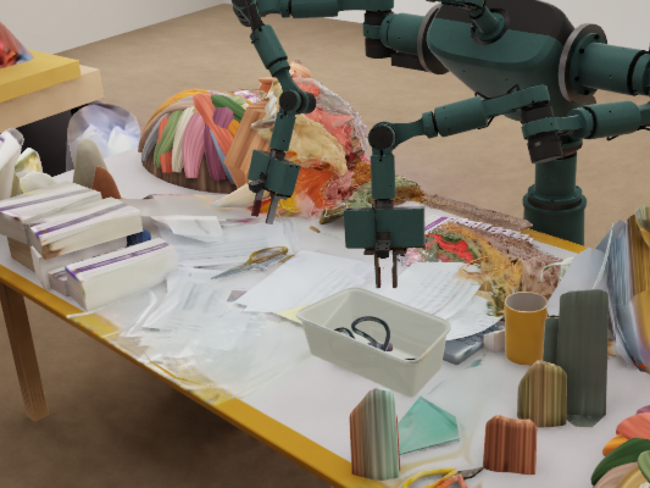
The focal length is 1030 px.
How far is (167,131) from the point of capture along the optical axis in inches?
116.40

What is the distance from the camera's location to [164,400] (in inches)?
123.45

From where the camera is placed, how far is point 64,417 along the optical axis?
3.09m

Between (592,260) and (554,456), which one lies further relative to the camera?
(592,260)

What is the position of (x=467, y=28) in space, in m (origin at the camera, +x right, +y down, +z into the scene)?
(0.313, -0.472, 2.264)

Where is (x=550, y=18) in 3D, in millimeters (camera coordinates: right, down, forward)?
(468, -467, 2148)

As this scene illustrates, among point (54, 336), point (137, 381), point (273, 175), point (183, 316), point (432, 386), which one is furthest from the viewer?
point (54, 336)

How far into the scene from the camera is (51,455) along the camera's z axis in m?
2.92

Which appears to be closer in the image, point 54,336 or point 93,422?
point 93,422

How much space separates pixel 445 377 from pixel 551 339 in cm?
23.2

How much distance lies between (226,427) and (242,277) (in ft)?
2.41

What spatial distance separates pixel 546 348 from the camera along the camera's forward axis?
187.3cm

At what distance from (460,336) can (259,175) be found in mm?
680

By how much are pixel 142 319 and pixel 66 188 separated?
0.50 metres

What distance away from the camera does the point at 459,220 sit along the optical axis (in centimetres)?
260.5

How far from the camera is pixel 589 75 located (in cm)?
212.8

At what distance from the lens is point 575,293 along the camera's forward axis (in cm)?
180.9
